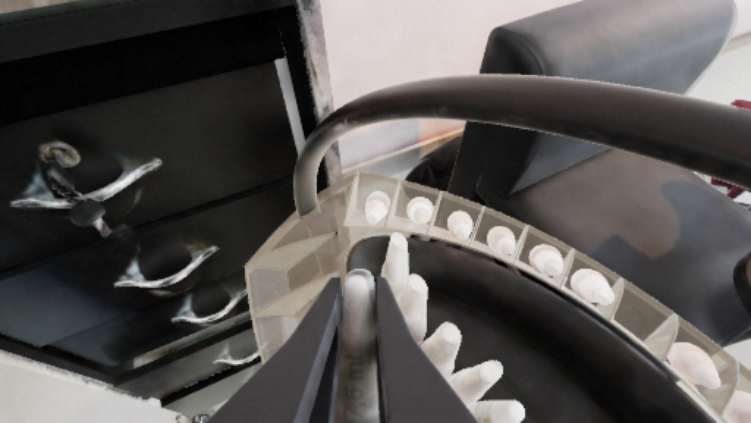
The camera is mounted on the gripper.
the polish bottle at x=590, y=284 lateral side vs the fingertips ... Right.
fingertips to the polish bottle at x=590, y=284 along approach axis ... 9 cm.
